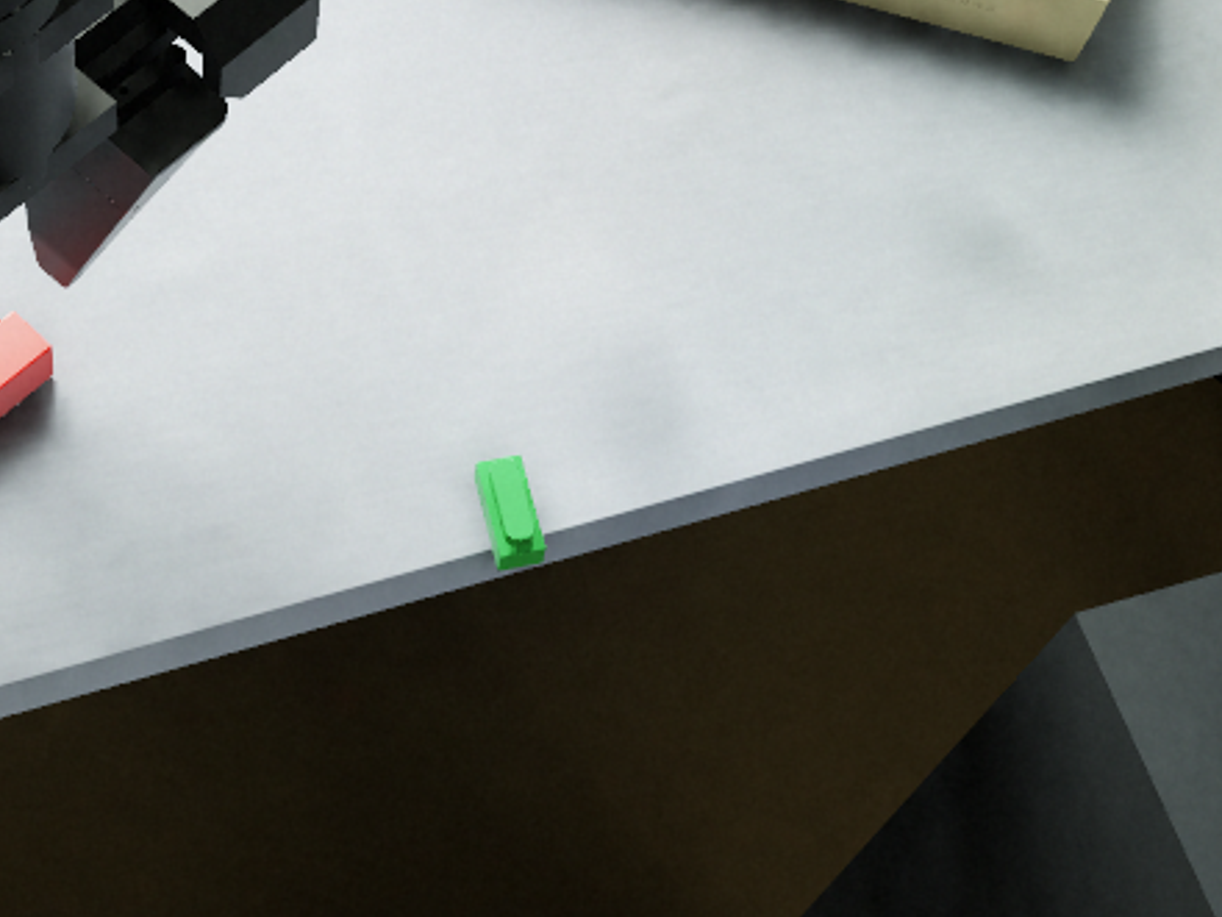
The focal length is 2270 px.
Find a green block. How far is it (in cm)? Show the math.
Position in the image: (523, 534)
Edge pixels: (496, 459), (523, 566)
Size in the image = √((523 − 496)² + (566 − 459)²) = 110 px
True size ≈ 3.0 cm
Distance = focal length × true size / size in the image = 2270 × 3.0 / 110 = 61.9 cm
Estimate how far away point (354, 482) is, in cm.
61.3
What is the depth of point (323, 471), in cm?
61.3
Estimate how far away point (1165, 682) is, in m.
0.628
